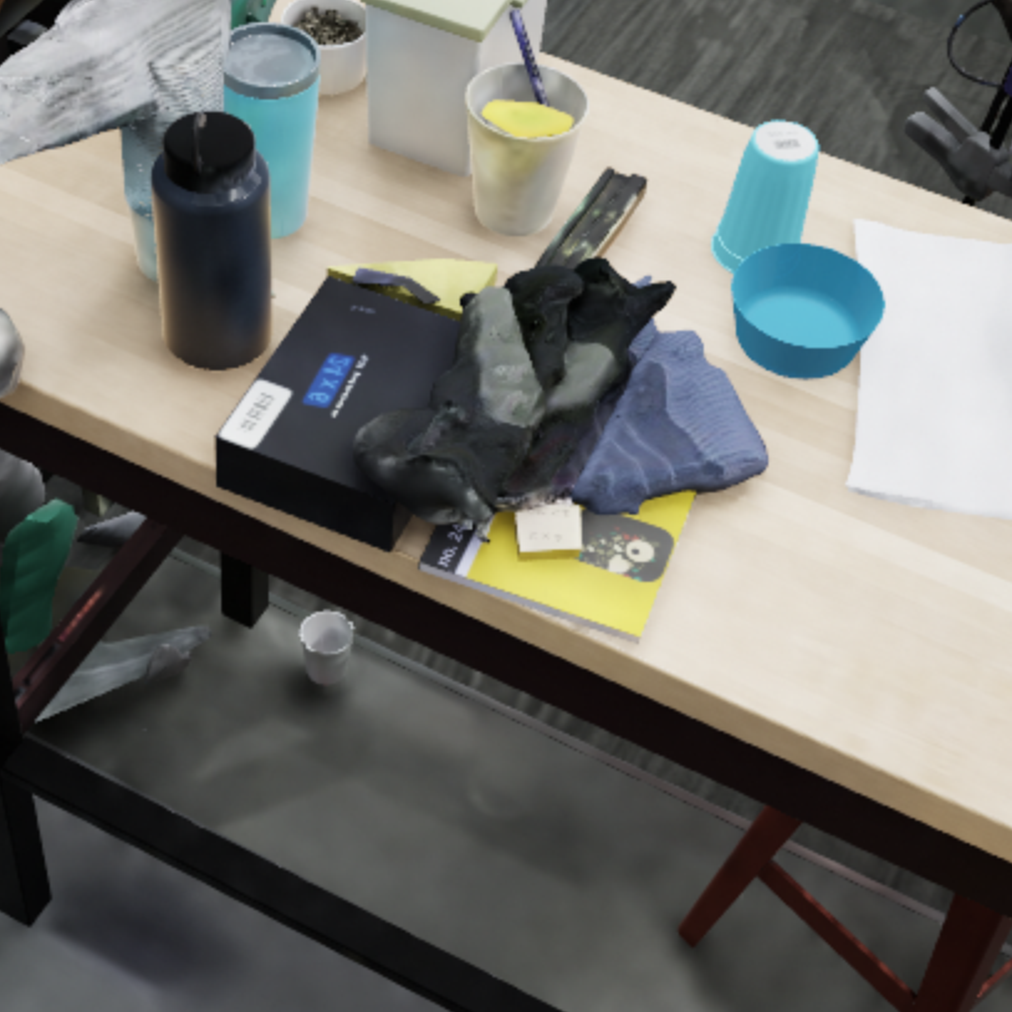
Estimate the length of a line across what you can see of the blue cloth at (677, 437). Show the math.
Actual size ~ 11.7 cm
Edges: (614, 408), (757, 474)
Apparent size = sqrt((757 - 614)**2 + (474 - 408)**2) = 157 px
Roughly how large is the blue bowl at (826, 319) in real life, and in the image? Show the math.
Actual size ~ 12.2 cm
Edges: (733, 312), (885, 312)
Apparent size = 885 - 733 = 152 px
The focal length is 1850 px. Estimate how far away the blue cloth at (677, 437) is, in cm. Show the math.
Depth = focal length * actual size / apparent size = 1850 * 11.7 / 157 = 137.9 cm
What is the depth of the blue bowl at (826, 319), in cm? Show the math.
Depth = focal length * actual size / apparent size = 1850 * 12.2 / 152 = 148.5 cm
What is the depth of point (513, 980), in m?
2.233
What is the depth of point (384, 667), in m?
2.524
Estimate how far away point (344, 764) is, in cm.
242.2
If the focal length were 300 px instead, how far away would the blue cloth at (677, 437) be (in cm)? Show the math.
Depth = focal length * actual size / apparent size = 300 * 11.7 / 157 = 22.4 cm
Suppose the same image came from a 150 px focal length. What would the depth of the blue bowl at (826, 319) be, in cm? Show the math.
Depth = focal length * actual size / apparent size = 150 * 12.2 / 152 = 12.0 cm
